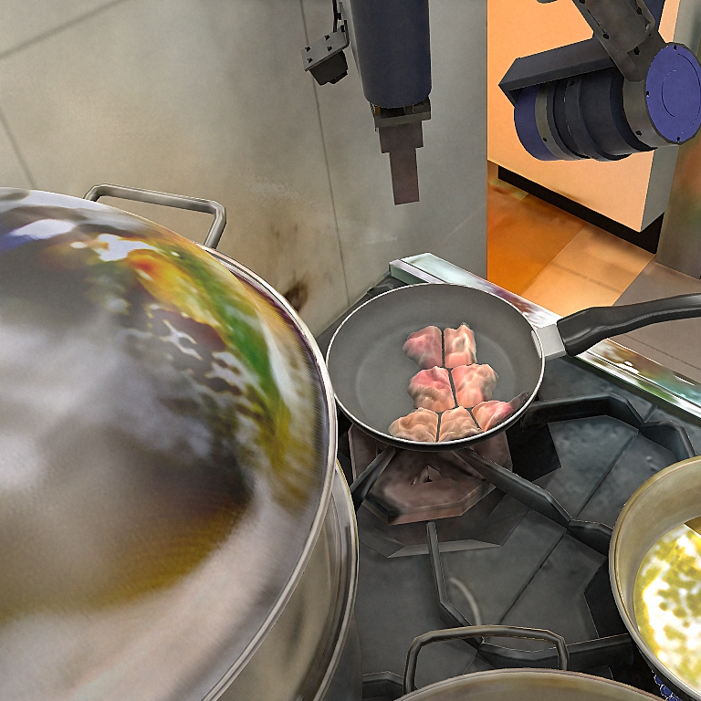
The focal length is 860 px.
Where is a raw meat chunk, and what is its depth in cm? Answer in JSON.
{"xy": [427, 357], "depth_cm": 75.1}
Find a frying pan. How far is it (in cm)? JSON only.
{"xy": [363, 368], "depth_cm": 75.4}
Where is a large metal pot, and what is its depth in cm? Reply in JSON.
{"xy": [347, 664], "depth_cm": 48.1}
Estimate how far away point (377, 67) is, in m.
0.527
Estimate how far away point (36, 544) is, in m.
0.271
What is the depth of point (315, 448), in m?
0.369
